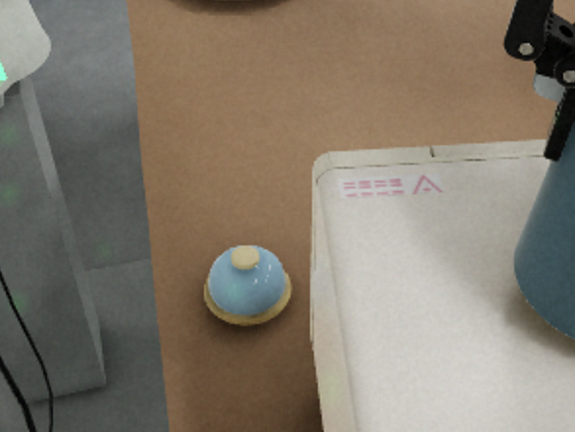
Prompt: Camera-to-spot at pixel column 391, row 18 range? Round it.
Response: About 0.92 metres.

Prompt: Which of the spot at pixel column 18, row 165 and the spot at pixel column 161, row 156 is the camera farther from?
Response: Farther: the spot at pixel column 18, row 165

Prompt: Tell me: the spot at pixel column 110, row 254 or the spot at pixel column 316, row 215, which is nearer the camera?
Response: Pretty sure it's the spot at pixel column 316, row 215.

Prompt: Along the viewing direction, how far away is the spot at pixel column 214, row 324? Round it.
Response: It's about 0.64 metres away.

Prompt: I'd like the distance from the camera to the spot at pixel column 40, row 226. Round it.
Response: Somewhere near 1.18 metres.

